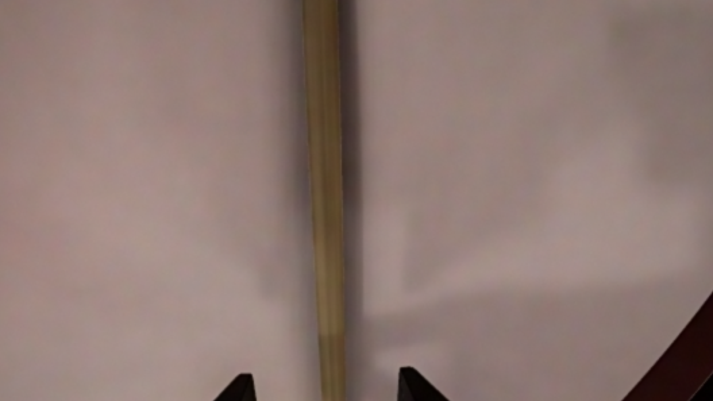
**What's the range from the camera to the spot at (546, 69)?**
That's 108 millimeters.

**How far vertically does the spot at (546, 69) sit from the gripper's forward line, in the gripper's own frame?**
Estimate: 68 millimeters up.

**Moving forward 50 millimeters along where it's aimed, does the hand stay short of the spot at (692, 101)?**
No.

